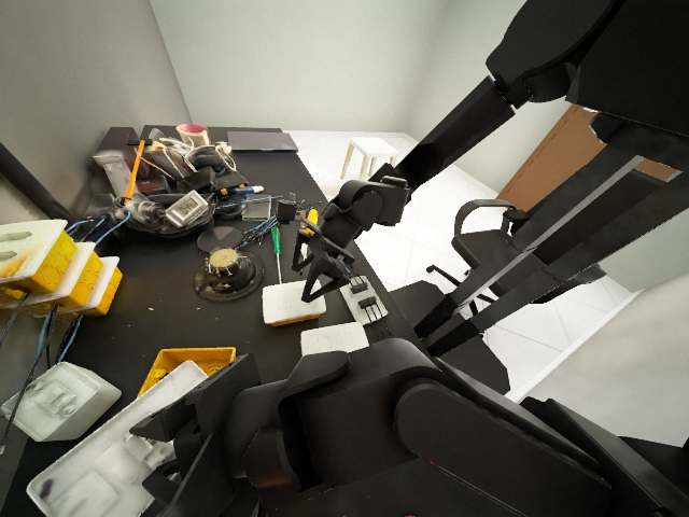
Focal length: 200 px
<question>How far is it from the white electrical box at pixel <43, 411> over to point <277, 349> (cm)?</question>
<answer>28.6</answer>
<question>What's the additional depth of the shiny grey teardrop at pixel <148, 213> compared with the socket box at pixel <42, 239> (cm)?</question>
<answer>17.1</answer>
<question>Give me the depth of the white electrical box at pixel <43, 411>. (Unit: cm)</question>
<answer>25.5</answer>
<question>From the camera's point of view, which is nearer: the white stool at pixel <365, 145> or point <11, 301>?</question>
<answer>point <11, 301></answer>
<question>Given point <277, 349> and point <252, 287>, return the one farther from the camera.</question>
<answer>point <252, 287></answer>
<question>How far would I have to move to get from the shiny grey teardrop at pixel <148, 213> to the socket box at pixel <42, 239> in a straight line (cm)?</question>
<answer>18.7</answer>
